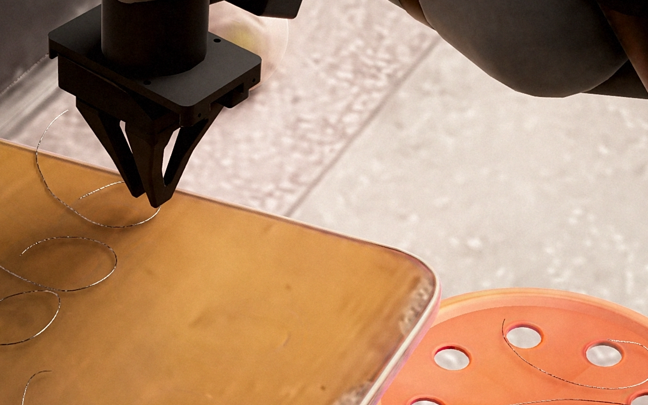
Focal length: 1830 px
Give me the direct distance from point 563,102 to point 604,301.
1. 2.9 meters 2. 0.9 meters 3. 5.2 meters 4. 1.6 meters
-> 2
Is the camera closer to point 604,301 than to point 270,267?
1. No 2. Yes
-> 1
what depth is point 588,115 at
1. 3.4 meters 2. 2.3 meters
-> 2
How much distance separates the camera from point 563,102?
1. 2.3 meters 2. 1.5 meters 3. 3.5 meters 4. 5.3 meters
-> 1
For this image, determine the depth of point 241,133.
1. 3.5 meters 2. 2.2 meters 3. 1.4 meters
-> 2
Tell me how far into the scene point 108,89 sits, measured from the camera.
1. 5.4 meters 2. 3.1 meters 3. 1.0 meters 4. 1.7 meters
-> 3
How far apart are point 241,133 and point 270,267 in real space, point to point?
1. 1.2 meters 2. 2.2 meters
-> 1
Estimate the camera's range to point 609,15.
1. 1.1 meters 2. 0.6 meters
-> 2
